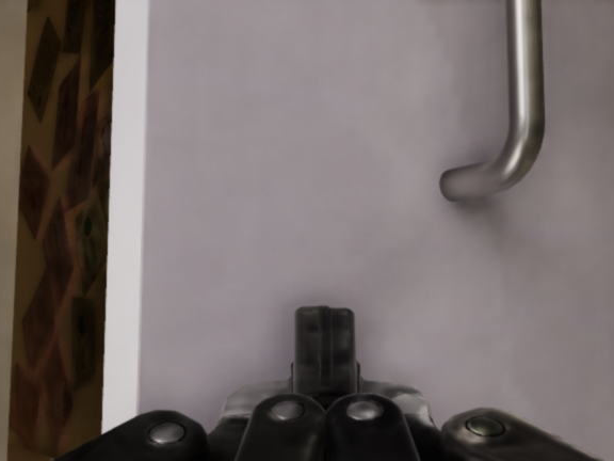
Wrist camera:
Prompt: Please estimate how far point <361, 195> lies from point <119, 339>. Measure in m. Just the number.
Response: 0.063

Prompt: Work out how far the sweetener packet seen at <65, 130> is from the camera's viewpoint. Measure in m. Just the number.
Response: 0.557

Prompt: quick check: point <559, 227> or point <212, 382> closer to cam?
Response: point <212, 382>

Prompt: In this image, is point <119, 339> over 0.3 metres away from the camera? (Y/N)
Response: N.

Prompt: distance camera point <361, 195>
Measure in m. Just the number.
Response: 0.205

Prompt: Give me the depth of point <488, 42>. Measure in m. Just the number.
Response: 0.232

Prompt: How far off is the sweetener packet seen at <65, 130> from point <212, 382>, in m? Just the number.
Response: 0.409

